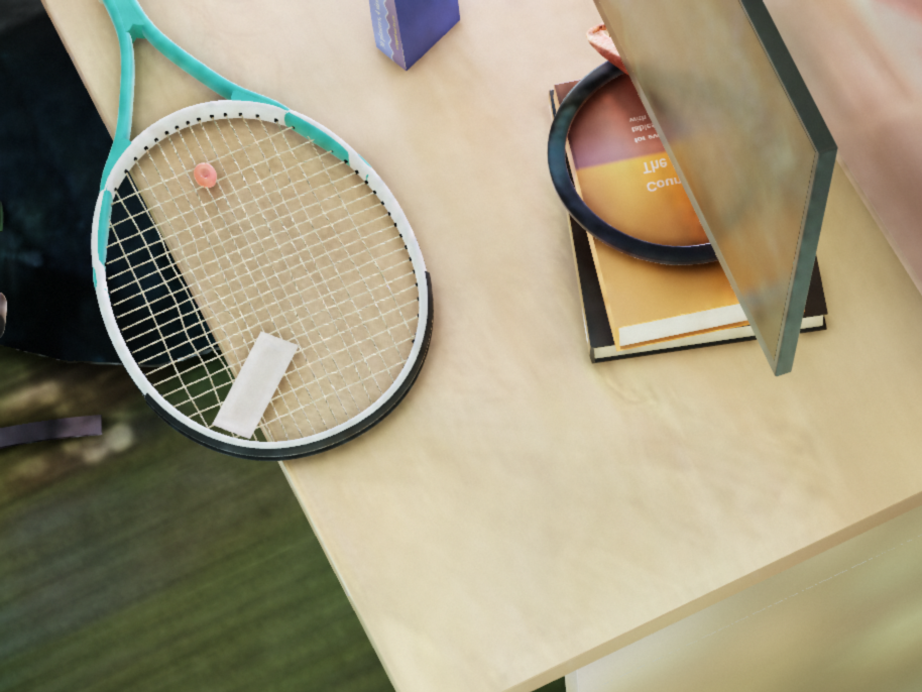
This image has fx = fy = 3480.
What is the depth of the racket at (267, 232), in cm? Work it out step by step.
Actual span: about 28.0 cm
Opposite edges: (92, 227), (415, 237)
Span in pixels = sqrt((415 - 92)^2 + (237 - 227)^2) = 323 px
Distance = focal length * actual span / span in pixels = 3480 * 28.0 / 323 = 301.7 cm
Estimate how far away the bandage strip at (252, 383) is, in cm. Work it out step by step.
Actual span: about 3.5 cm
Opposite edges: (238, 375), (273, 394)
Span in pixels = sqrt((273 - 238)^2 + (394 - 375)^2) = 40 px
Distance = focal length * actual span / span in pixels = 3480 * 3.5 / 40 = 304.5 cm
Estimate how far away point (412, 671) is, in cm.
283.3
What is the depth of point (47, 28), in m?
3.87
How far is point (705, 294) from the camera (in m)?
2.89
